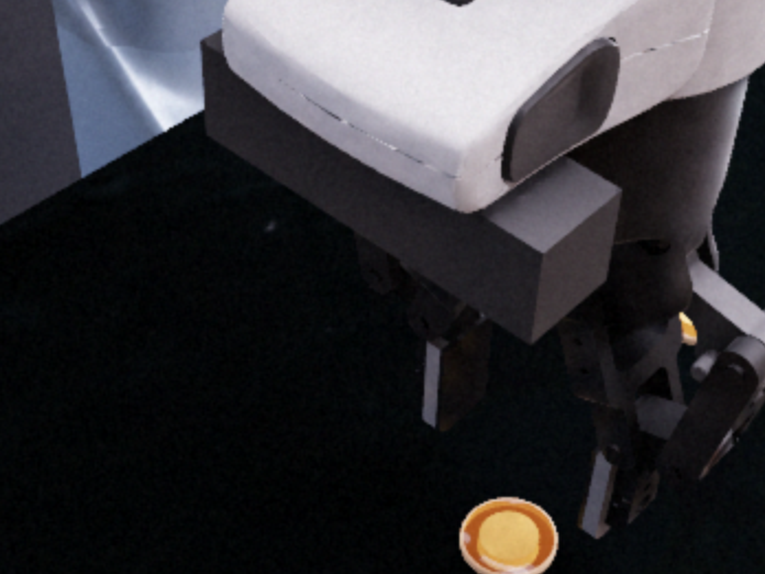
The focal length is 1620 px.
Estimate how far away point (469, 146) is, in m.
0.29
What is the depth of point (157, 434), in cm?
51.3
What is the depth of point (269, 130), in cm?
33.3
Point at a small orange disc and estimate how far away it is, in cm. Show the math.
Pixel: (495, 548)
Edges: (459, 541), (557, 541)
Size in the image = 557 - 459 = 98 px
Real size ≈ 3.0 cm
Depth = focal length * real size / size in the image = 1620 * 3.0 / 98 = 49.6 cm
